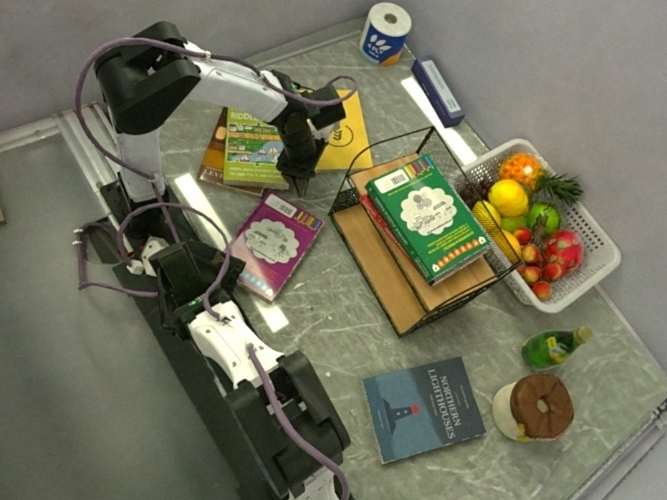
Question: How far off is the wire mesh shelf located at (406, 300) from whoever took this picture, in m? Round it.
Answer: 1.06m

Question: Of point (370, 83) and the green book located at (438, 238), which sits deeper in the scene?
Answer: Point (370, 83)

Question: Say which is nearer to the lens: the blue book located at (400, 403) or the paper roll located at (381, 28).
Answer: The blue book

Question: Depth reading at the large yellow fruit located at (519, 204), in m? Round it.
Answer: 1.06m

Question: What distance separates point (421, 362) from the camera, in m? Round it.
Answer: 1.03m

Question: What is the direct line distance between the blue book located at (400, 403) and the paper roll located at (381, 28), in m? Round it.
Answer: 0.83m

Question: From this vantage point, how far off is point (402, 152), in m? Round it.
Answer: 1.22m

